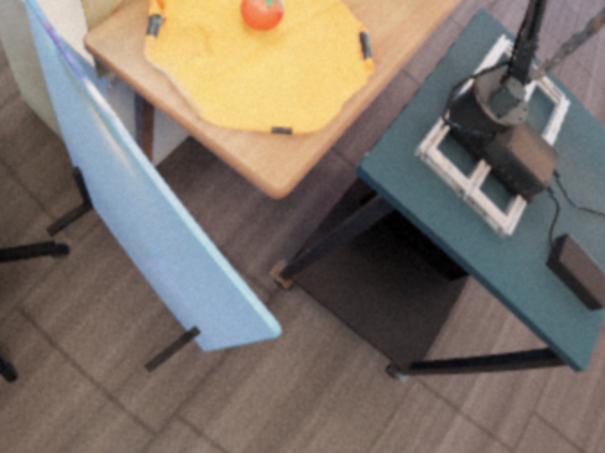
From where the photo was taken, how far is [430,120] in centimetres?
69.2

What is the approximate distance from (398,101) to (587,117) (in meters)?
0.854

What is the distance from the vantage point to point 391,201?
0.642m

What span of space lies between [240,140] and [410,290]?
84.8cm

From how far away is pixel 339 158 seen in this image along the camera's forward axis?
1474 millimetres

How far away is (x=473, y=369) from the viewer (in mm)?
926

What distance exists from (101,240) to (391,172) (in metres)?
0.864

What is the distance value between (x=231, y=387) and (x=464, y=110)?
0.905m

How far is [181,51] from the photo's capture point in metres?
0.547

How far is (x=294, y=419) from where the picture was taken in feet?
3.917

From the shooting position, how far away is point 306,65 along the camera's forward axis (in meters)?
0.599

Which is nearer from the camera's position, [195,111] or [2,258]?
[195,111]

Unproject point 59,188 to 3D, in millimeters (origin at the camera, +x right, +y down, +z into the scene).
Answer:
(-681, -95, 1170)

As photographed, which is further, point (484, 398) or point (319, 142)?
point (484, 398)

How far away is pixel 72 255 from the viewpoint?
113.5cm

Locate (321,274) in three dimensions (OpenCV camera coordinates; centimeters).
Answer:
(4.8, 12.4, 118.1)

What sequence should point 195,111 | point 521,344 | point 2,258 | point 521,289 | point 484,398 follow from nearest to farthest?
1. point 195,111
2. point 521,289
3. point 2,258
4. point 484,398
5. point 521,344
